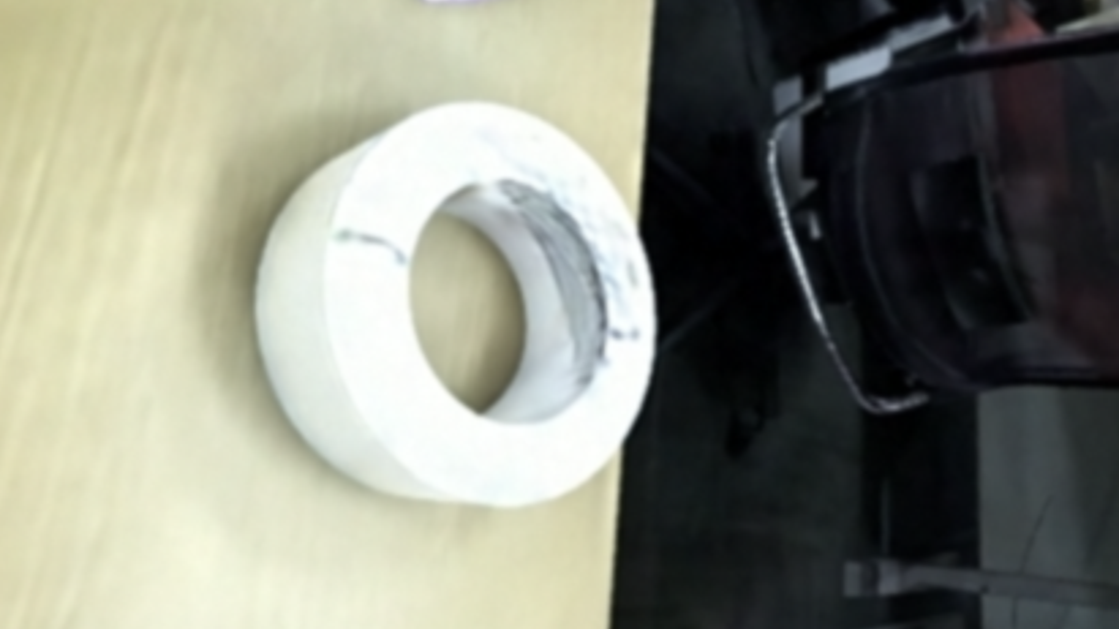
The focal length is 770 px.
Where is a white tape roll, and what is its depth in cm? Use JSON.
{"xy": [387, 390], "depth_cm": 21.5}
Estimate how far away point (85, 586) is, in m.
0.20
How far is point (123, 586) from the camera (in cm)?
20.5
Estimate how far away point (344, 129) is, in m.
0.27
